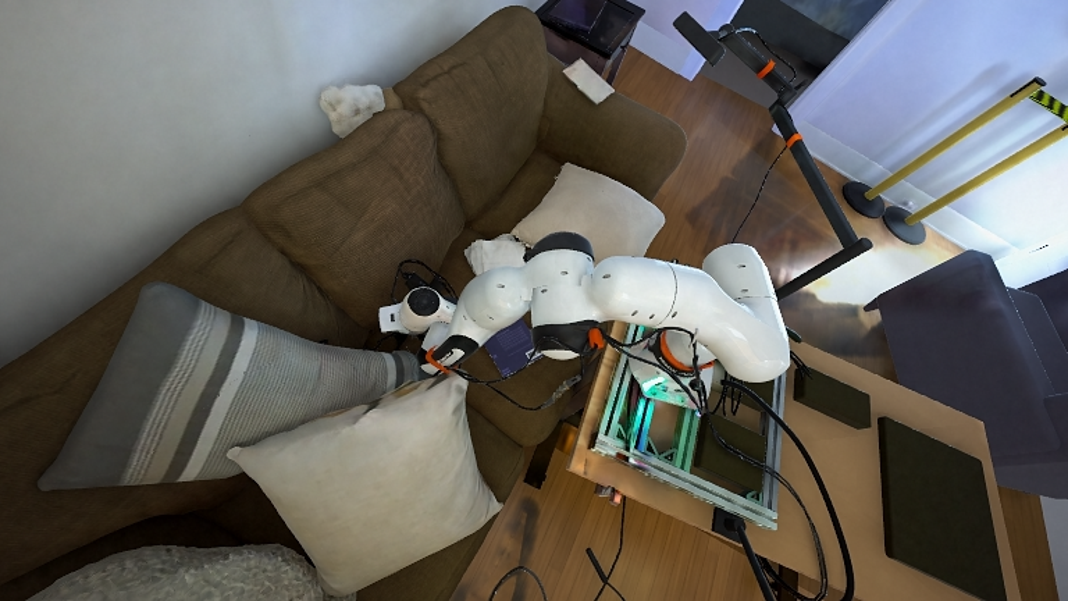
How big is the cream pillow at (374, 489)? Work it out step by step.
Physical size ≈ 38.1 cm
Opposite edges: (343, 407), (404, 567)
Size in the image = √((404 - 343)² + (567 - 407)²) = 171 px
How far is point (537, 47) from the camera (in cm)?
134.4
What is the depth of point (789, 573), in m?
1.47
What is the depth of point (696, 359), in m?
0.59
